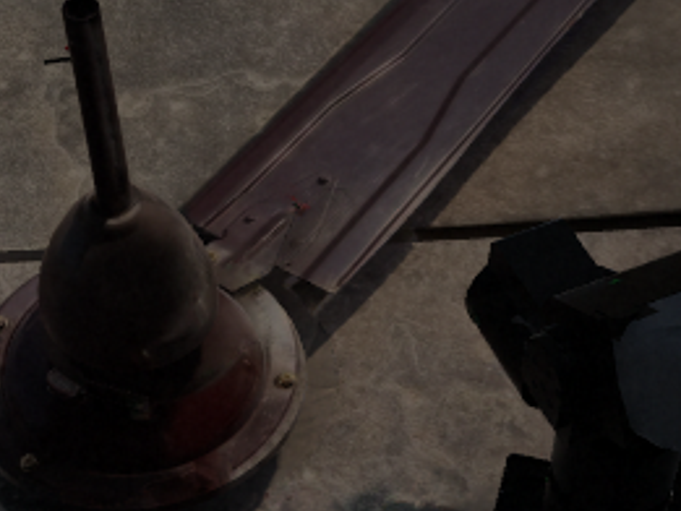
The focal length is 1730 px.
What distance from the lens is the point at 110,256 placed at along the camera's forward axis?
0.93 m

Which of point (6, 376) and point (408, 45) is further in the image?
point (408, 45)

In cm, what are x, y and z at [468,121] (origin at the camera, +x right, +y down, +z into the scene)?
(8.4, -8.9, 116.2)

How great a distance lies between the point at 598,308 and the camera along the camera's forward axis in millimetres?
690

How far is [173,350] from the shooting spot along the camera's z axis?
3.158ft

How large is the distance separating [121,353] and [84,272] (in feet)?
0.17

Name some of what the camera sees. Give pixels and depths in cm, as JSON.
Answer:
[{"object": "fan motor hub", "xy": [61, 384], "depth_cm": 97.7}]

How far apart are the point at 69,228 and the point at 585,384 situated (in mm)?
347

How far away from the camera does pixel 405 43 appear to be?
3.955ft

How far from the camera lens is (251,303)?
1069mm

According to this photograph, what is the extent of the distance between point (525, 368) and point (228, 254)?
15.16 inches

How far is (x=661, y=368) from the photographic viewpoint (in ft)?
2.17

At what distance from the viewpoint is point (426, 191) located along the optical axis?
1.12 metres

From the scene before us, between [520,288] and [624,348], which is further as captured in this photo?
[520,288]

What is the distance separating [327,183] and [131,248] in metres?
0.23

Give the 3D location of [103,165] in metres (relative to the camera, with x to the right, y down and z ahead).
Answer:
(-0.124, -0.047, 0.902)

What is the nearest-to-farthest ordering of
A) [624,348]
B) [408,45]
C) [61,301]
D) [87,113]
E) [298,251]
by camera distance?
[624,348] → [87,113] → [61,301] → [298,251] → [408,45]

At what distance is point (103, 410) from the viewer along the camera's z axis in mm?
982
